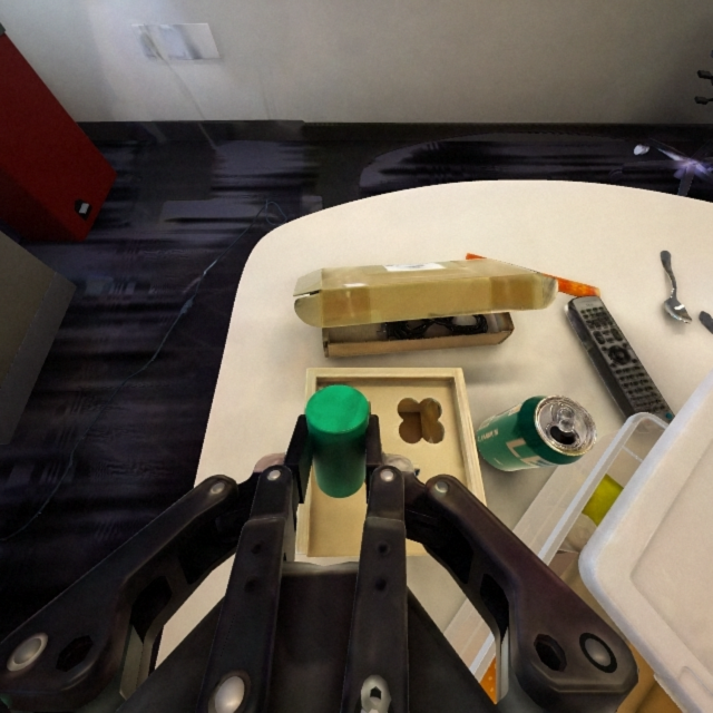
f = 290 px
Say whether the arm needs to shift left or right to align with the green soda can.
right
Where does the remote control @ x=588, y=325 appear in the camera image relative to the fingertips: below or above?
above
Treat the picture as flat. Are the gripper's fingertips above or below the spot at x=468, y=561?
above
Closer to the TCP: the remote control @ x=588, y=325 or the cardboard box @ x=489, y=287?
the cardboard box
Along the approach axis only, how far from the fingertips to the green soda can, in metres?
0.094 meters
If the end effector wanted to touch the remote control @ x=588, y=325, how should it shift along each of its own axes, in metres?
0.347 meters right, then 0.025 meters down, then 0.278 meters forward
